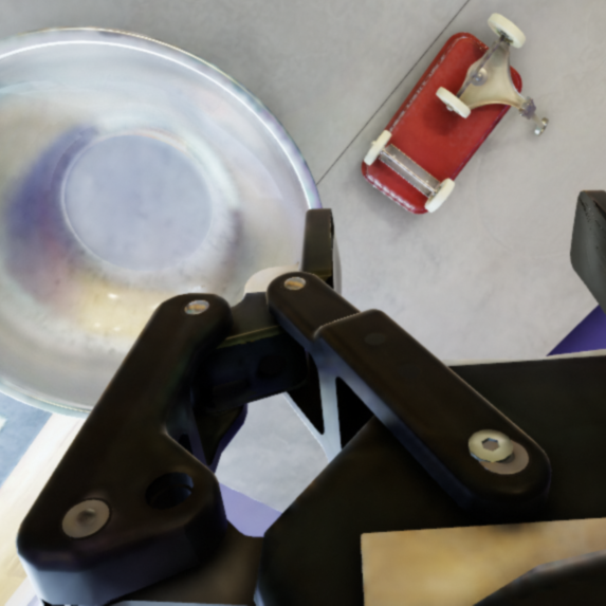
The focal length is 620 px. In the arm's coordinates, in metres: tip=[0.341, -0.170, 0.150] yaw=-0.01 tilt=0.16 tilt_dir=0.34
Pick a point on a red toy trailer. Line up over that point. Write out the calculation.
Red toy trailer: pixel (437, 105)
Spot straight below the gripper: (334, 102)
Gap right in the picture ≈ 0.054 m
Gap up in the picture ≈ -0.002 m
Picture right, in the arm's axes = (cos(yaw), sin(yaw)) = (cos(-0.01), sin(-0.01)) = (1.000, -0.010)
Picture up, in the arm's axes = (-sin(yaw), cos(yaw)) = (0.010, 1.000)
Move = gap right × picture right + gap up × picture up = 0.054 × (1.000, -0.010) + (-0.002) × (0.010, 1.000) = (0.054, -0.003) m
Goal = tip + move = (0.341, -0.170) + (0.054, -0.003) = (0.395, -0.173) m
Distance to move = √(0.054² + (-0.003)²) = 0.054 m
Lined up to begin with (within 0.02 m)? 0.054 ≥ 0.02, so no
